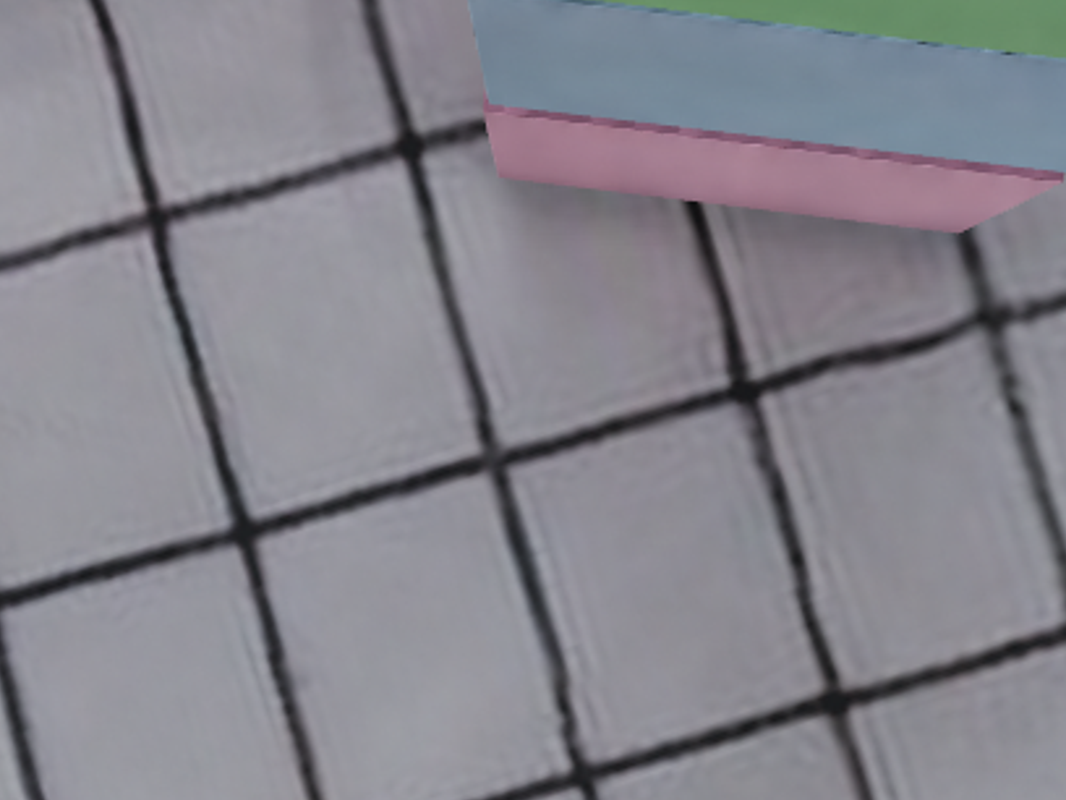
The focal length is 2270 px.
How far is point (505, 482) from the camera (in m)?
0.339
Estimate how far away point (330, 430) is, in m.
0.339
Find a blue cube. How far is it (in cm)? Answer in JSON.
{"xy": [536, 69], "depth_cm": 24.1}
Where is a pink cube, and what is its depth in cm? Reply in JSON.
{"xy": [693, 158], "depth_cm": 29.1}
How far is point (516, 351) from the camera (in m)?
0.340
